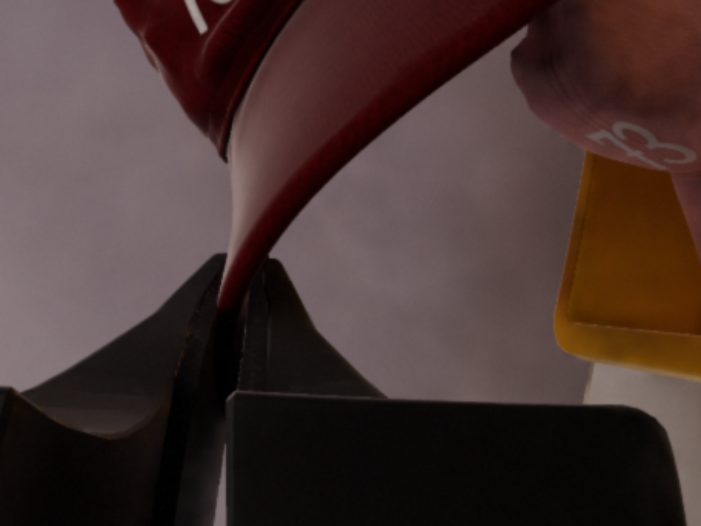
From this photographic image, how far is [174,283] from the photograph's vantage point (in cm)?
41.3

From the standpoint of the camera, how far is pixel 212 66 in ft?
0.57

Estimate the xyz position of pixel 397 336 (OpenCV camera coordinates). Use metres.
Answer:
(0.027, 0.041, 0.441)

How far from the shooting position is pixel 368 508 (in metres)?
0.03

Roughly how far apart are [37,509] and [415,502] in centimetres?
2.1

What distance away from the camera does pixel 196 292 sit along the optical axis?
11.5 centimetres

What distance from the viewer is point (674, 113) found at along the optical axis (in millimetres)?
204

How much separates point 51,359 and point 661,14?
335mm

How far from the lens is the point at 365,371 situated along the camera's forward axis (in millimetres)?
434

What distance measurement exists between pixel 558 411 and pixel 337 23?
4.10 inches

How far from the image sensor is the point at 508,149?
0.47 m

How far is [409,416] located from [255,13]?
0.14 m

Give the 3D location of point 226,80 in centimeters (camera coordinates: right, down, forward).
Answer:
(-2.9, -4.3, 17.9)

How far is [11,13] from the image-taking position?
1.331ft

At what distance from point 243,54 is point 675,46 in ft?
0.42

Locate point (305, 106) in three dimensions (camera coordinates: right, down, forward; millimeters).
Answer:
(-6, -23, 113)

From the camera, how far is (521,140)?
0.48 meters
